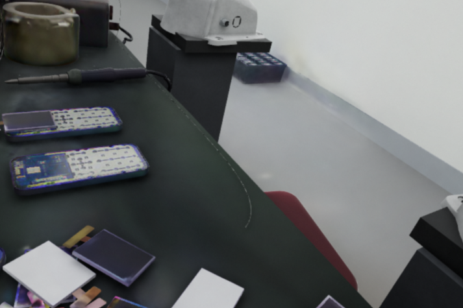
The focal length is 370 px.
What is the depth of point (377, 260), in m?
1.416
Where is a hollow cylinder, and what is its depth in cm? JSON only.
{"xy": [28, 32], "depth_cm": 48.9}
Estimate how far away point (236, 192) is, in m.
0.354
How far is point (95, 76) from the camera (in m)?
0.489
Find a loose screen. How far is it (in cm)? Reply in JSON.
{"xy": [37, 276], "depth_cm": 23.2}
